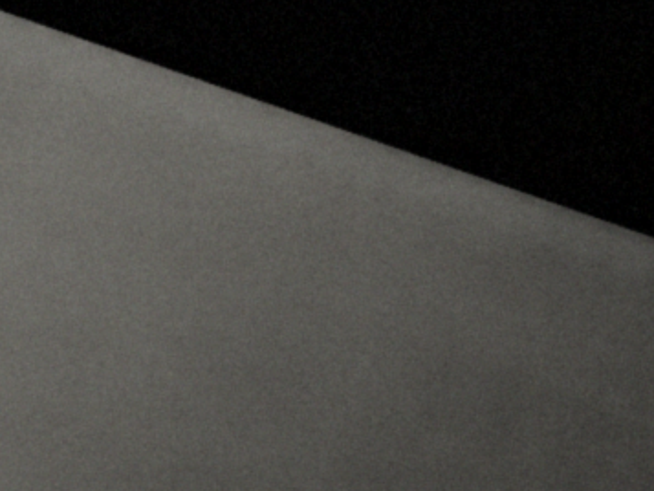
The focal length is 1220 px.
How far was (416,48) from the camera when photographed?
0.21 m

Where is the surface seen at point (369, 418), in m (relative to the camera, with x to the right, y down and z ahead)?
(0.006, 0.024, 0.170)

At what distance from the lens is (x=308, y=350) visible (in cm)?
17.5

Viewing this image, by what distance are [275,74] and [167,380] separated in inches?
2.42

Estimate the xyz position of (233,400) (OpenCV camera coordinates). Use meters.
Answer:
(-0.013, 0.022, 0.171)

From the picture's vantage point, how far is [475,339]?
17.7cm

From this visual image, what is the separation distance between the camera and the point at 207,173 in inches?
7.42

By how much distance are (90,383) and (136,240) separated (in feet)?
0.08

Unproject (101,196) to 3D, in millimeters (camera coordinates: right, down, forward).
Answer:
(-34, -7, 186)

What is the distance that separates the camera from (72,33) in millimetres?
210

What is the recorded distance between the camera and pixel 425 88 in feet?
0.68

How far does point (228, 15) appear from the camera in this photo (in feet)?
0.70

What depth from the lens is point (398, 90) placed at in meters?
0.21

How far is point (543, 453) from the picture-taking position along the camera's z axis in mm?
169
